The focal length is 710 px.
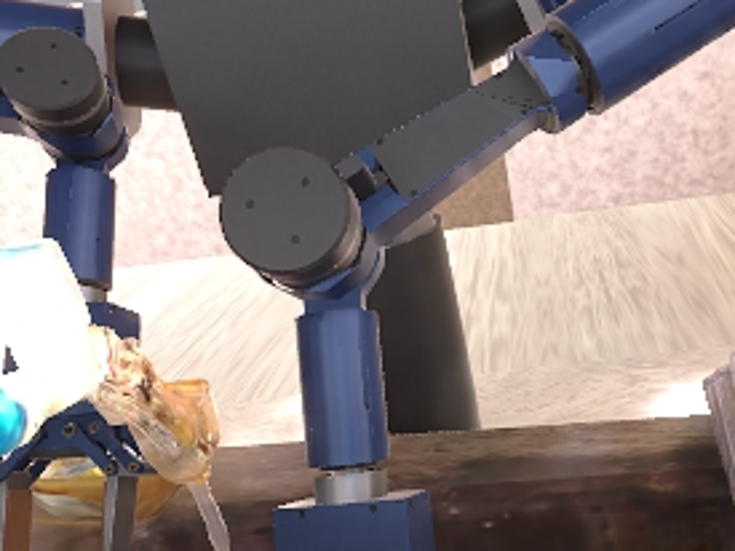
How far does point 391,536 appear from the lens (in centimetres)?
37.6

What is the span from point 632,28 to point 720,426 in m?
0.446

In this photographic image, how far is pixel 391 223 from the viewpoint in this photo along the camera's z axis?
385 millimetres

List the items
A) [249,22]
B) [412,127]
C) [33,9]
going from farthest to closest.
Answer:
[33,9] > [249,22] > [412,127]

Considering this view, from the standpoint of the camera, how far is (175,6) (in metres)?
0.725

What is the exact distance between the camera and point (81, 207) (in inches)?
22.99

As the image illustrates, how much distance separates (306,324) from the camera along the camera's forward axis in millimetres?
414

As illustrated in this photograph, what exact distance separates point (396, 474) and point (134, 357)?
50.0 cm

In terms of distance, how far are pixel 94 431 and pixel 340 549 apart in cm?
22.6

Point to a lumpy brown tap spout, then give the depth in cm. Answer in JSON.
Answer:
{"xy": [121, 351], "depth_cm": 30.4}

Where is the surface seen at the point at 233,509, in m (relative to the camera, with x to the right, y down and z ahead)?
(-0.140, 0.251, 0.772)

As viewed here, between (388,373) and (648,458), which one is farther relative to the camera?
(388,373)

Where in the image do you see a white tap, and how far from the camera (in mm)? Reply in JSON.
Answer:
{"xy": [36, 290], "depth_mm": 269}

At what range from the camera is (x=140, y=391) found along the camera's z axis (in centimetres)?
30.5

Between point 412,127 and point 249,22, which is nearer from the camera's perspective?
point 412,127

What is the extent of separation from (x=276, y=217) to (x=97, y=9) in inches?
18.94

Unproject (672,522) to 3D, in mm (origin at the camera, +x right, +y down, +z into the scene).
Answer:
(290, 236, 623)

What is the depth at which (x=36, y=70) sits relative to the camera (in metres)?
0.537

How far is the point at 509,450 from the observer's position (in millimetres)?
742
